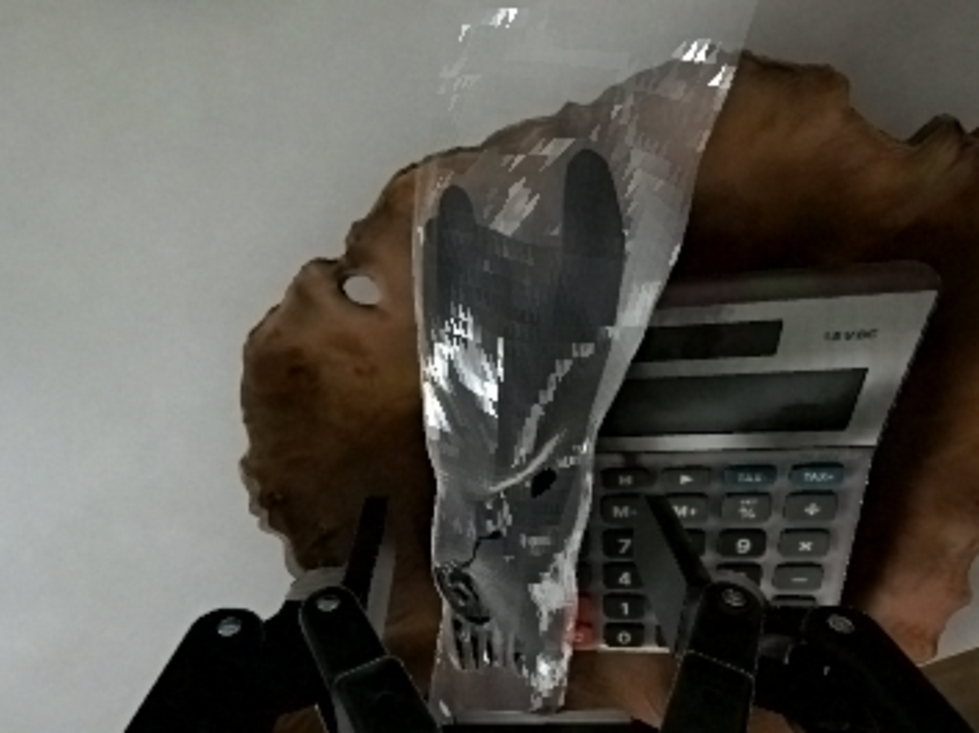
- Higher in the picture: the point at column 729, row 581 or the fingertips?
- the fingertips
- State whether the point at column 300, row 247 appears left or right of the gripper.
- left
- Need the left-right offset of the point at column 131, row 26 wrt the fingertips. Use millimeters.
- 103 millimeters to the left
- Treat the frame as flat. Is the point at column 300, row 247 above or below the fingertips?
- above
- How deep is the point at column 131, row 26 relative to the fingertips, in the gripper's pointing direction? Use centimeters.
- 4.7 centimeters
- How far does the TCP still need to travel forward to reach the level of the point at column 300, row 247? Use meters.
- 0.047 meters
